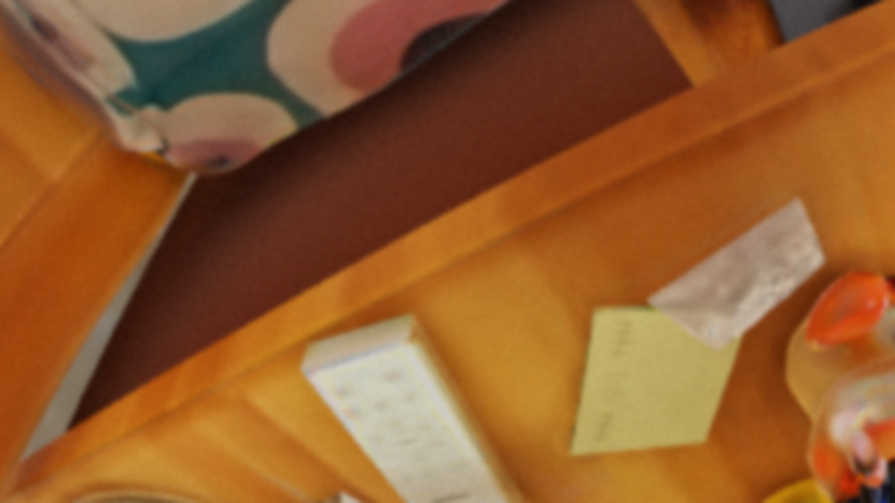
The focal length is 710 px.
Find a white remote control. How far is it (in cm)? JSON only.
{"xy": [382, 411], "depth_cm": 26.0}
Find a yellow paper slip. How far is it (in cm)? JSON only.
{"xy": [656, 403], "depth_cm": 26.4}
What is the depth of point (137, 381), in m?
0.408
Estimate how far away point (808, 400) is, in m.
0.226
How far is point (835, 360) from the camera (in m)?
0.212
